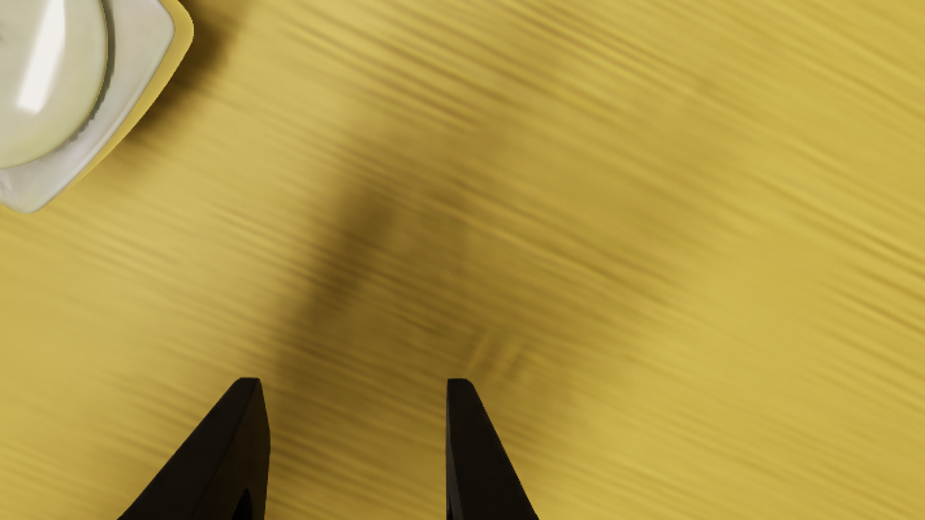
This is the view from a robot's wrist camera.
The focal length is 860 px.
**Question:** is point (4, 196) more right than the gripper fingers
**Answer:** no

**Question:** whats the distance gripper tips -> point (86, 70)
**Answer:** approximately 0.100 m

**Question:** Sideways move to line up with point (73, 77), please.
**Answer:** left by 0.062 m

